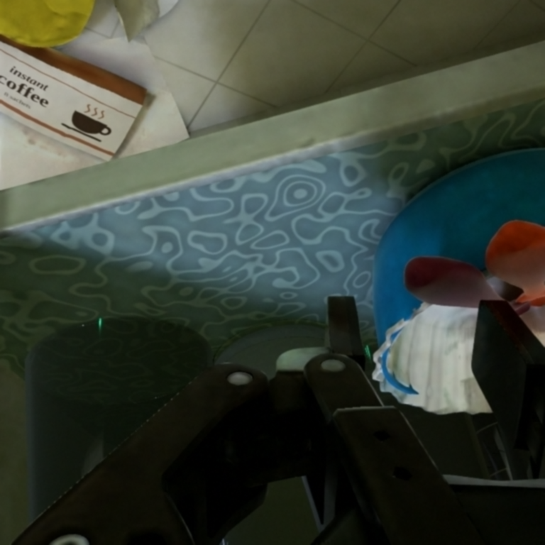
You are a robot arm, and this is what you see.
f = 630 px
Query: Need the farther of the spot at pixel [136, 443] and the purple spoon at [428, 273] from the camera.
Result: purple spoon at [428, 273]
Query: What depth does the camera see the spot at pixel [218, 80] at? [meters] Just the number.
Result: 0.622
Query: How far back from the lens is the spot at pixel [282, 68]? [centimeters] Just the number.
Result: 62.3
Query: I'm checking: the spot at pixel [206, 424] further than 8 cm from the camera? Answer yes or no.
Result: Yes
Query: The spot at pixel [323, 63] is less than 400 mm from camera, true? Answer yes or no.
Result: No
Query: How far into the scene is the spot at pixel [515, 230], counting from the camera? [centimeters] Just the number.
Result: 15.6
